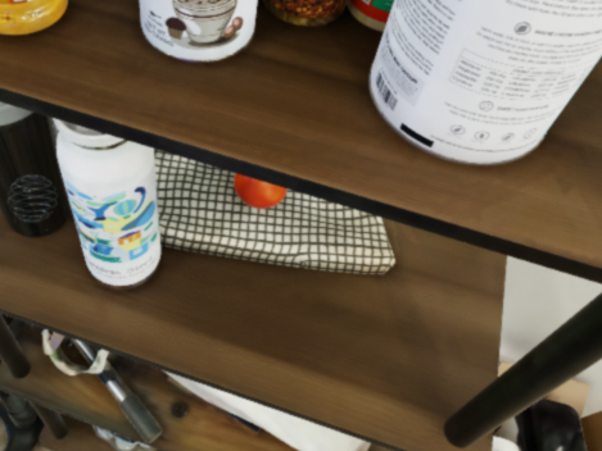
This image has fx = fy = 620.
From the camera's viewpoint, the farther of the spot at (182,368) and the large white canister at (474,98) is the spot at (182,368).
The range from the camera to the spot at (439,78) is 28.8 cm.
Looking at the spot at (77,188) and the spot at (206,67), the one further back is the spot at (77,188).
